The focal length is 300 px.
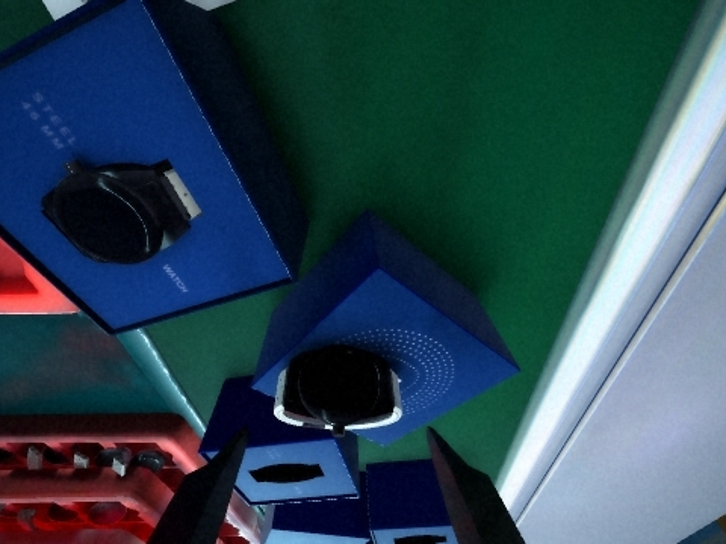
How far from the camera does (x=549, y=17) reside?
160 millimetres

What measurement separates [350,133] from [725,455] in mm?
655

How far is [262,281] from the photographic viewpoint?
6.00 inches

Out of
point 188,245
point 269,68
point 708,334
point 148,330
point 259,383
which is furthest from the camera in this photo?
point 708,334

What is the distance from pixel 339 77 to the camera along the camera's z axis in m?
0.165

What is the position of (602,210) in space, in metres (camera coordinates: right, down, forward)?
(0.166, -0.043, 0.225)

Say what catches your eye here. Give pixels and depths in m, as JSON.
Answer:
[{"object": "blue box", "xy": [133, 64], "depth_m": 0.097}, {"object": "blue lid", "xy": [416, 293], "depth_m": 0.158}, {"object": "watch", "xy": [321, 395], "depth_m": 0.150}]

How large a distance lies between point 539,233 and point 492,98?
0.343 feet

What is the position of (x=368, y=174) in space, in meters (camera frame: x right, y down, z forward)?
(0.001, -0.064, 0.197)

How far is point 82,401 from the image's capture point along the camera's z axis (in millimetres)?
333

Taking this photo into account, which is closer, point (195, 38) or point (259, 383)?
point (195, 38)

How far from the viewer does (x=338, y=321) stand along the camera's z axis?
0.540ft

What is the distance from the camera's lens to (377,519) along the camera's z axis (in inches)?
14.60

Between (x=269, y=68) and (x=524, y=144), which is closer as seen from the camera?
(x=269, y=68)

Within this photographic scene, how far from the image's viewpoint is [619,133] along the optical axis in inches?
7.71

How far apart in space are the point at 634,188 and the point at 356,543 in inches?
18.81

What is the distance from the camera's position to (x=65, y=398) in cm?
33.0

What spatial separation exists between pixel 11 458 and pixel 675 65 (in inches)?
31.24
